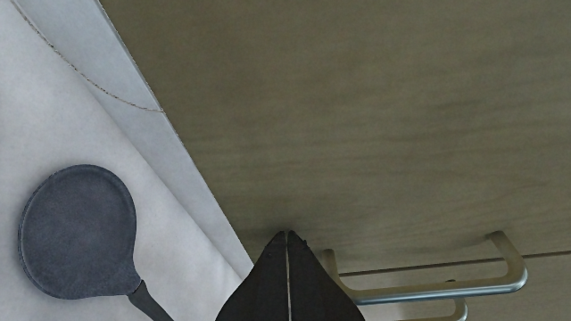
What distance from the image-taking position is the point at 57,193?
0.361 m

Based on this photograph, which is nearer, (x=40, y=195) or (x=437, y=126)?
(x=437, y=126)

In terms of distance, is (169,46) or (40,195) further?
(40,195)

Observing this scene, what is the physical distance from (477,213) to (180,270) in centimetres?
70.8

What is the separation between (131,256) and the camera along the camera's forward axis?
1.549 feet

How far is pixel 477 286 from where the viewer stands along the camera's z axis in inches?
4.98

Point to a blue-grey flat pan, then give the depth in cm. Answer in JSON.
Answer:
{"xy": [69, 218], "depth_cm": 37.3}

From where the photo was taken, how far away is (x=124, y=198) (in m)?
0.485

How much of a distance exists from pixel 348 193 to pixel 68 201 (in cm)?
44.9

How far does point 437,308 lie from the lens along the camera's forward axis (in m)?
0.281

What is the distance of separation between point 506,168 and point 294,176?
9.2cm

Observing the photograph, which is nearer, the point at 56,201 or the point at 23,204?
the point at 23,204

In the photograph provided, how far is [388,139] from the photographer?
3.63 inches

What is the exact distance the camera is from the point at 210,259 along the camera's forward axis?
850mm

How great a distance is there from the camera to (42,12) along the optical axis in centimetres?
35.8

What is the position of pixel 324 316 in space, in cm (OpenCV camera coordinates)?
(1.0, 4.0, 6.4)

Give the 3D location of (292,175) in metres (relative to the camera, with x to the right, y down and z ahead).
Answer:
(0.003, 0.006, 0.104)
